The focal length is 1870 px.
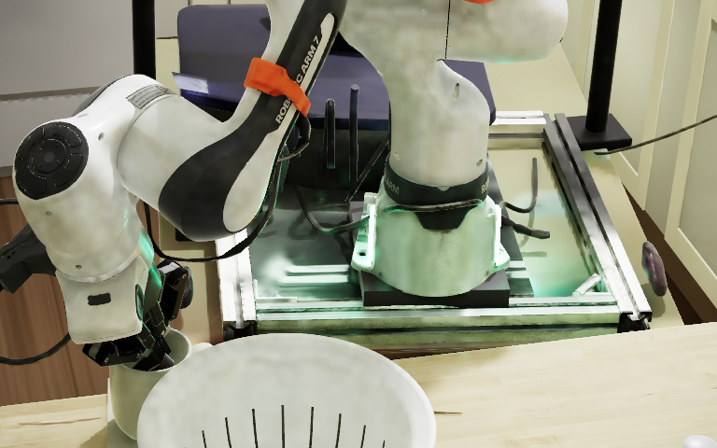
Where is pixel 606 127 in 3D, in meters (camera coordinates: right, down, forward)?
(0.345, -0.135, 2.609)

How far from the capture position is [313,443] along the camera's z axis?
1.798 m

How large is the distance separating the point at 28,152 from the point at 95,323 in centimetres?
17.4

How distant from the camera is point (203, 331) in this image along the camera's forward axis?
2.194 metres

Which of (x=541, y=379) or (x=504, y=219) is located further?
(x=504, y=219)

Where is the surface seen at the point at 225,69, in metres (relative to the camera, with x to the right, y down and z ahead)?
(-0.172, -0.200, 2.420)

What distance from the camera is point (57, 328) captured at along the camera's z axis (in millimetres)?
3661

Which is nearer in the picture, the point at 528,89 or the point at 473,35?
the point at 473,35

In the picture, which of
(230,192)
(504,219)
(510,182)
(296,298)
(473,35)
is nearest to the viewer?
(230,192)

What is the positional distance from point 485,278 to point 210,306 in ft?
1.085

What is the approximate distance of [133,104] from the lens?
162.9 cm

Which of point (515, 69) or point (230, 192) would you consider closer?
point (230, 192)

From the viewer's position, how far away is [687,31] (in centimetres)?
354.5

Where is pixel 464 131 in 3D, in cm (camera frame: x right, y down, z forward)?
(11.7, -10.3, 207.5)

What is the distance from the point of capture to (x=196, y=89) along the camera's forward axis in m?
2.364

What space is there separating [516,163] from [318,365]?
0.853m

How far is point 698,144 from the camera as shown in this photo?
3.547 metres

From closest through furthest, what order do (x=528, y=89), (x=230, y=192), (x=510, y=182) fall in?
(x=230, y=192) < (x=510, y=182) < (x=528, y=89)

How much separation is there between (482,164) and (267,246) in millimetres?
307

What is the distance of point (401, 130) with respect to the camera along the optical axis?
209.4cm

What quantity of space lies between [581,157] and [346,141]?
34.6cm

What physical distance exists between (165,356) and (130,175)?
0.284 meters

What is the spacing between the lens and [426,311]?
2174 millimetres
